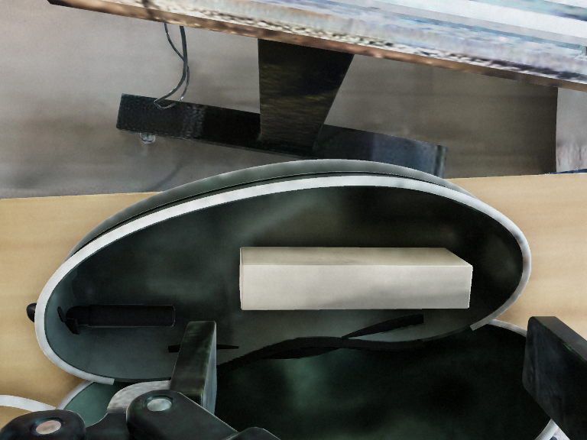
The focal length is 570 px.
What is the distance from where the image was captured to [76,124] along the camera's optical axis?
1.139 meters

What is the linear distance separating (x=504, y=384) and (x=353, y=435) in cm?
5.6

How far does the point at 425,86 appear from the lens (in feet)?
3.878

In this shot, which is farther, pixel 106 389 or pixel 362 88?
pixel 362 88

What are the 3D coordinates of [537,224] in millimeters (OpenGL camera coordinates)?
(95, -2, -221)

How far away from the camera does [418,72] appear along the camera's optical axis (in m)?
1.183

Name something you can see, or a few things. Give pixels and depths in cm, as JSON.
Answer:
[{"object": "rectangular block", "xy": [317, 282], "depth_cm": 18.0}]

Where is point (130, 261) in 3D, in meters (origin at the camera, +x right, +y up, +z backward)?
(-0.056, -0.014, -0.196)

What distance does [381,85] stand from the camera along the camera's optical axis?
117.7 cm

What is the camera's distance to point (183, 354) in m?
0.131

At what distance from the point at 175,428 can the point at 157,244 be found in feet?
0.342

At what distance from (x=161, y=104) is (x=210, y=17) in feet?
1.975

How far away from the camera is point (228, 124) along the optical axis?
1037mm

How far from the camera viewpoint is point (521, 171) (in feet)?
3.875

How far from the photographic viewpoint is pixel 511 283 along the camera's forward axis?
0.652 feet

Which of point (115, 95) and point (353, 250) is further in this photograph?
point (115, 95)

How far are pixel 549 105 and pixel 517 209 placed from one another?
1.098m

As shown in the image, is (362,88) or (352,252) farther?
(362,88)
